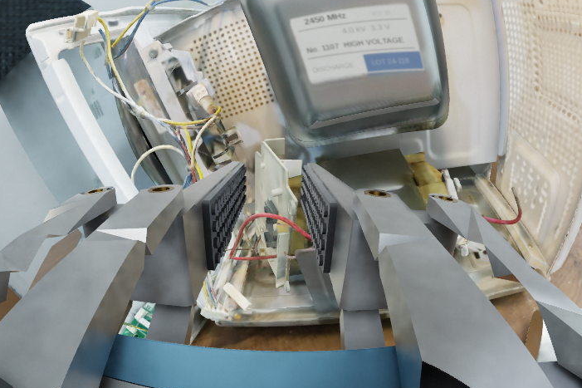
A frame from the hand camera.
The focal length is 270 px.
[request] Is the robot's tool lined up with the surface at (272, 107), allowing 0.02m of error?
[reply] no
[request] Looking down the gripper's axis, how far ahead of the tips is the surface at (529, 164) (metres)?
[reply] 0.031
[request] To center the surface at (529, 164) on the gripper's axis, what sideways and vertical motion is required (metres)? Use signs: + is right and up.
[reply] [0.221, 0.023]
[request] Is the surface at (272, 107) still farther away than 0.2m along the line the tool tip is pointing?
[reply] no
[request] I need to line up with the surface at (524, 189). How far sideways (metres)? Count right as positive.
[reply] 0.228
